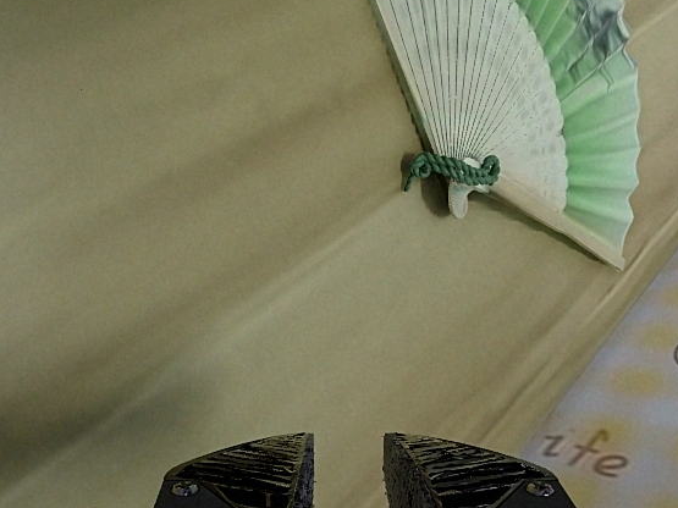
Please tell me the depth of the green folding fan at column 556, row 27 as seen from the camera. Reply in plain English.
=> Judging by eye, the green folding fan at column 556, row 27 is 38.2cm from the camera.
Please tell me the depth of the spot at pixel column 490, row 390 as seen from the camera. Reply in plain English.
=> Judging by eye, the spot at pixel column 490, row 390 is 37.6cm from the camera.
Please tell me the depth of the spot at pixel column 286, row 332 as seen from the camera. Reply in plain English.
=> Judging by eye, the spot at pixel column 286, row 332 is 27.2cm from the camera.
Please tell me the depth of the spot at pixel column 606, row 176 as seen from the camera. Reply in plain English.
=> Judging by eye, the spot at pixel column 606, row 176 is 42.8cm from the camera.
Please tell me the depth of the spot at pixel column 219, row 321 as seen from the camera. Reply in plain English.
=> Judging by eye, the spot at pixel column 219, row 321 is 24.9cm from the camera.
